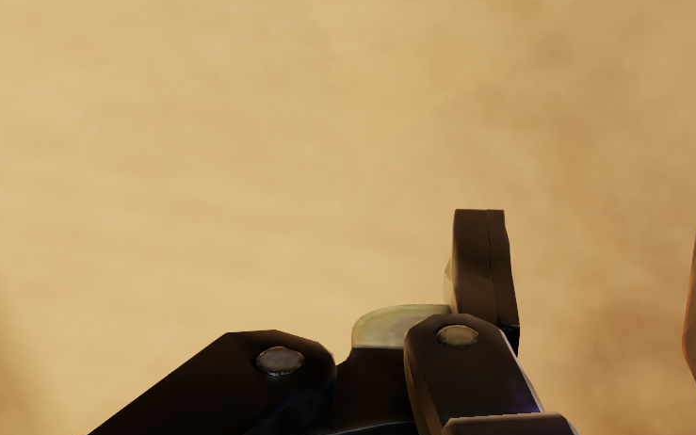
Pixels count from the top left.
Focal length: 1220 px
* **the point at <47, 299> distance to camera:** 0.381 m
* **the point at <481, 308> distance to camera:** 0.137 m
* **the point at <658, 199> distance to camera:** 0.335 m
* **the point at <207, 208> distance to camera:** 0.360 m
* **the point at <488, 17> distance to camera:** 0.323 m
